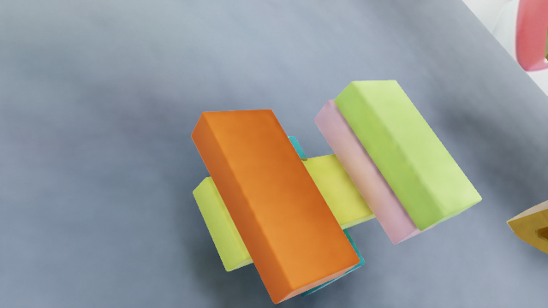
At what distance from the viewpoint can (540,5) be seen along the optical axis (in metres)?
0.552

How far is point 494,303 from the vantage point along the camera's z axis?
248mm

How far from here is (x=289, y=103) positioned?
25.4 cm

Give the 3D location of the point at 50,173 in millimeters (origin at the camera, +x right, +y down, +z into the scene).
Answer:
(-81, 7, 155)

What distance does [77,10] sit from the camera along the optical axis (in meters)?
0.207

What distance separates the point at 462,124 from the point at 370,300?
0.224 metres

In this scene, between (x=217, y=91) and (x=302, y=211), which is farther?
(x=217, y=91)

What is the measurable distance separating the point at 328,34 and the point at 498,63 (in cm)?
30.2

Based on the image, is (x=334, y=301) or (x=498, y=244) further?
(x=498, y=244)

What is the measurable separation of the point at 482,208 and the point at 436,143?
6.20 inches

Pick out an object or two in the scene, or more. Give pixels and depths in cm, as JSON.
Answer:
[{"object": "light green block", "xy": [407, 148], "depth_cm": 16.1}, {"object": "pink block", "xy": [328, 116], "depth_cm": 17.9}, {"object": "orange block", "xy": [283, 203], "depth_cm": 13.1}]

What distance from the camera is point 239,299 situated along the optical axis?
6.52 inches

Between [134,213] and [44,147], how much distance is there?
1.62 inches

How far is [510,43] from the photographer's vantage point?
0.605m

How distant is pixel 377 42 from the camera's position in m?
0.370

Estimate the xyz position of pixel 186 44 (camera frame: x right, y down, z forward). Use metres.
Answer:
(-0.048, -0.060, 0.235)

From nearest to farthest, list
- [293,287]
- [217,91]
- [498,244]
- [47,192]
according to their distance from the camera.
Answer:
[293,287] < [47,192] < [217,91] < [498,244]

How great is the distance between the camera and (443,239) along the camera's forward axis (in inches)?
10.12
